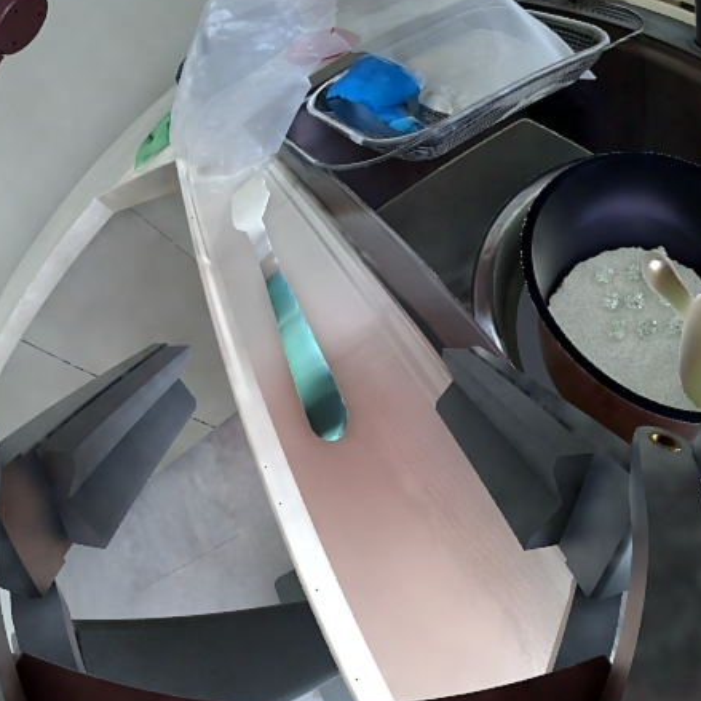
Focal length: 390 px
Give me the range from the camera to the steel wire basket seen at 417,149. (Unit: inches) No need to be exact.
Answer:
11 inches
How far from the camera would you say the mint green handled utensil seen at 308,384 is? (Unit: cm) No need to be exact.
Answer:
18 centimetres
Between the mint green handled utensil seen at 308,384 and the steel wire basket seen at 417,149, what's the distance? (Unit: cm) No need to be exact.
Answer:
21 centimetres
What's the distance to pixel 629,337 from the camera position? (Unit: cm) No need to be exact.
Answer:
29 centimetres
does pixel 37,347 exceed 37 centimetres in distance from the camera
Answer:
yes
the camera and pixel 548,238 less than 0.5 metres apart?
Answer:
yes
